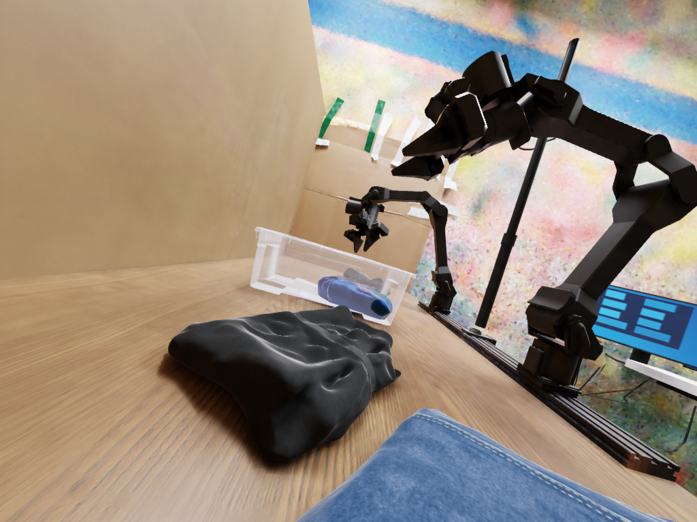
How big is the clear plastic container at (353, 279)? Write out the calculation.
Actual size ~ 34.8 cm
Edges: (255, 256), (402, 298)
Size in pixels = sqrt((402 - 255)**2 + (298 - 256)**2) = 153 px
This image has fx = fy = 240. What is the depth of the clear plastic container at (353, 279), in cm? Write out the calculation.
Depth = focal length * actual size / size in pixels = 240 * 34.8 / 153 = 54.6 cm
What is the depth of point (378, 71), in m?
1.433
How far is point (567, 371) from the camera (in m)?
0.385
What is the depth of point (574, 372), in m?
0.397
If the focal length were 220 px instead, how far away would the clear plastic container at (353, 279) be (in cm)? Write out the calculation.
Depth = focal length * actual size / size in pixels = 220 * 34.8 / 153 = 50.0 cm
